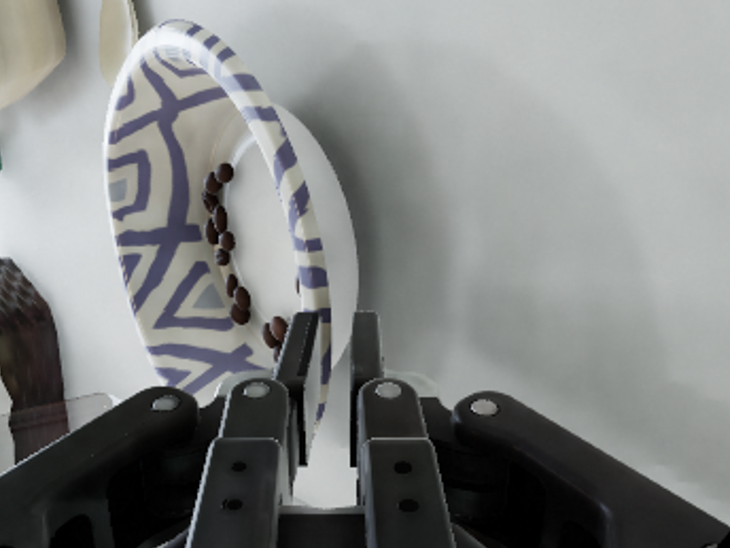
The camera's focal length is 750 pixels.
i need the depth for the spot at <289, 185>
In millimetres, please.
191 millimetres
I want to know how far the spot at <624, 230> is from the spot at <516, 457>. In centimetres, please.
5.8 centimetres
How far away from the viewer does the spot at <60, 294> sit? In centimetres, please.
52.7 centimetres
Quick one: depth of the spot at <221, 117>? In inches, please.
10.8 inches
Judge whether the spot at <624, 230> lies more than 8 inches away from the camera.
Nope
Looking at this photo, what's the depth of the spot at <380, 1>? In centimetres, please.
20.3 centimetres
